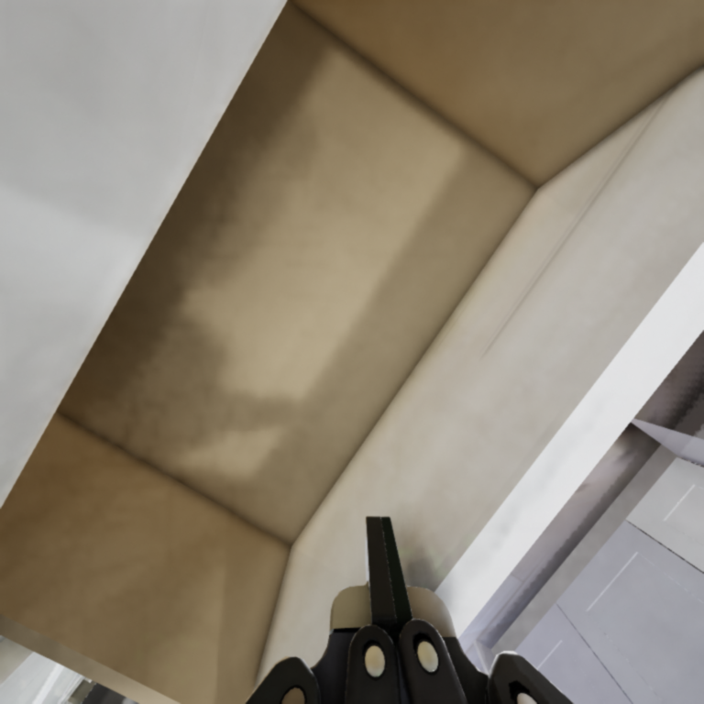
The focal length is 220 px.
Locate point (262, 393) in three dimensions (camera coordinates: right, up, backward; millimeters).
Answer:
(-89, -42, -215)

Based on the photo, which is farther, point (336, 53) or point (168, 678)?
point (336, 53)

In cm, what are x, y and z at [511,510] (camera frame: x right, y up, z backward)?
(5.4, -5.4, -7.3)

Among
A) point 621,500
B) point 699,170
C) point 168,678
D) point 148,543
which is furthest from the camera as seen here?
point 621,500

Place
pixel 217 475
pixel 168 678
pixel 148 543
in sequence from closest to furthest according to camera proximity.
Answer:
pixel 168 678, pixel 148 543, pixel 217 475

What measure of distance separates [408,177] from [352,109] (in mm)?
76

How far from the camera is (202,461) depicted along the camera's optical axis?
22.1 centimetres

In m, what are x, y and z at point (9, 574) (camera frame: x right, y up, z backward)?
(-0.200, -0.130, -0.126)

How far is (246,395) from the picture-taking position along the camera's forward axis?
21.5cm

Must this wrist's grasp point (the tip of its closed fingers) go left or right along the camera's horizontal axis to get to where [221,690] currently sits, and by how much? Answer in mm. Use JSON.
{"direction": "left", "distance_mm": 92}

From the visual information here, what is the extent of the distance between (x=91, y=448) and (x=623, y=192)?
42.8 centimetres

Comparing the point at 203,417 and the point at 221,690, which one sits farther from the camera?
the point at 203,417

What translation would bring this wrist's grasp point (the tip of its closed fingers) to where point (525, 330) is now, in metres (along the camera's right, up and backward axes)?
(0.077, 0.093, -0.013)

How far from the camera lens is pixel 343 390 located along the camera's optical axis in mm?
216

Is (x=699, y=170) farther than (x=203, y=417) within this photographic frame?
No

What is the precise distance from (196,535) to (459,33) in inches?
17.12

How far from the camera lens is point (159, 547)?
172 millimetres

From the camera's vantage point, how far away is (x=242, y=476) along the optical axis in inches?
8.79

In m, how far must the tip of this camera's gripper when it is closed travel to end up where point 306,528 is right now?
0.175

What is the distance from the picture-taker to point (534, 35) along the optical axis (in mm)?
127

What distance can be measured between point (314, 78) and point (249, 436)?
335mm

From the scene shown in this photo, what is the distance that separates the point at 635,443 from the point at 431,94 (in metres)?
1.609

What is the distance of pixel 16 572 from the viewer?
12.7 centimetres

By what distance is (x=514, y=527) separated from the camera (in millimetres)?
74

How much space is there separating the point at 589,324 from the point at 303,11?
1.069 feet

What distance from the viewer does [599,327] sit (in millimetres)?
78

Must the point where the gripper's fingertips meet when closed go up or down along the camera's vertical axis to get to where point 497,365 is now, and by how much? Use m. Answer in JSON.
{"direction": "up", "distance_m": 0.075}
